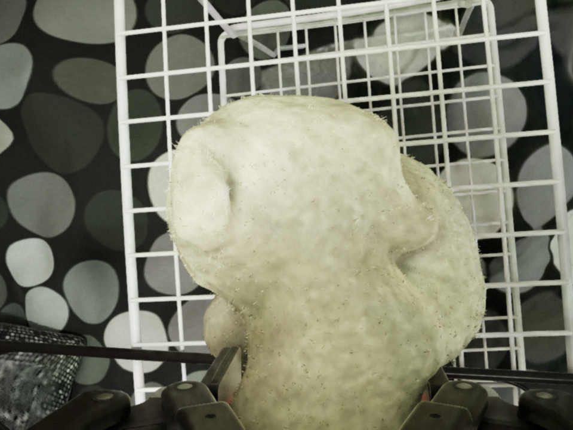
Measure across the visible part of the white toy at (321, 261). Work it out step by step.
Actual span ≈ 9.2 cm
Edges: (211, 301), (463, 211)
Apparent span = √((463 - 211)² + (301 - 211)²) = 268 px
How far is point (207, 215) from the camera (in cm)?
14.4
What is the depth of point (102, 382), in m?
0.730
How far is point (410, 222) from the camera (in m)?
0.175
